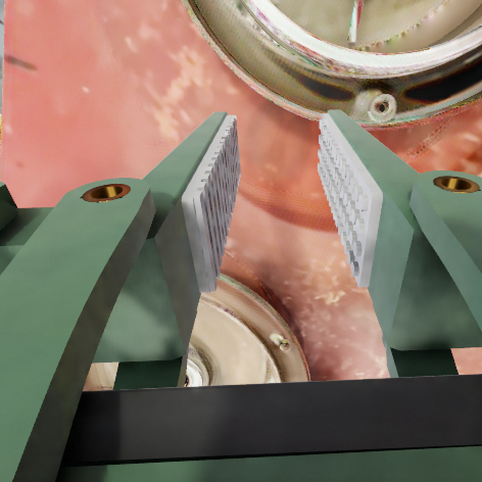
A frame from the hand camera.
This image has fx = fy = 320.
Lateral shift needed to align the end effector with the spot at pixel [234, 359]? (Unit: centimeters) Left: 3.3 cm
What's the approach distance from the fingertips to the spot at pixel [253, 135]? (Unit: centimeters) Approximately 7.3 cm
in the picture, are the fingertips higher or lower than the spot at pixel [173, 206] Higher
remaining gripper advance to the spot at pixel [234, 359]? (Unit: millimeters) Approximately 32 mm
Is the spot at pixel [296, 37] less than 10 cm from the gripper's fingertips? Yes
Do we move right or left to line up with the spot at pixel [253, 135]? Left
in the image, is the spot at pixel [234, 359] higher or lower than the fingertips Lower
